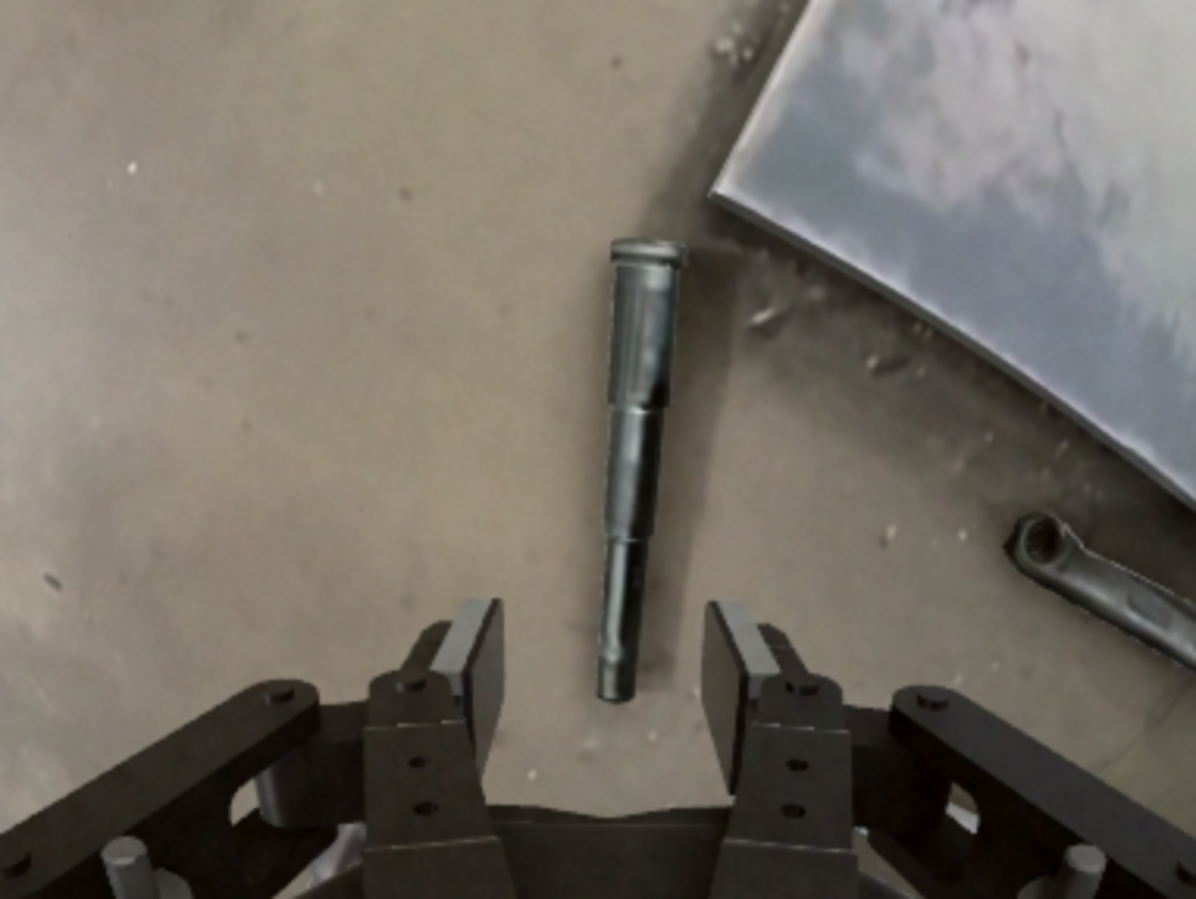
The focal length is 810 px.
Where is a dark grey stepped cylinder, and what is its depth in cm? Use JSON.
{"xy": [640, 280], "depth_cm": 24.7}
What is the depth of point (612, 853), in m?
0.076
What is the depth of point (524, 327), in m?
0.274
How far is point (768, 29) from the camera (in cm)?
25.0
